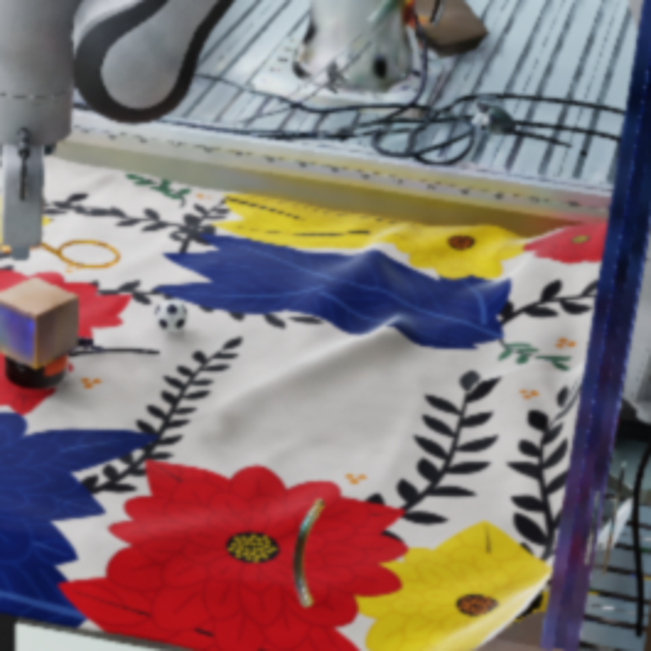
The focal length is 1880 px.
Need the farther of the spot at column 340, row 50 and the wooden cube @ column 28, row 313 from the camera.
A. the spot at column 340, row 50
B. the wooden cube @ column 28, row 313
A
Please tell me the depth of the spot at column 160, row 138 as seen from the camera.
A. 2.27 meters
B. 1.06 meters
A
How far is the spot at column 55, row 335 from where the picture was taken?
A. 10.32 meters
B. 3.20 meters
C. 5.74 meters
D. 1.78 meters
D
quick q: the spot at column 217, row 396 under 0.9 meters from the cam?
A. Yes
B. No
B
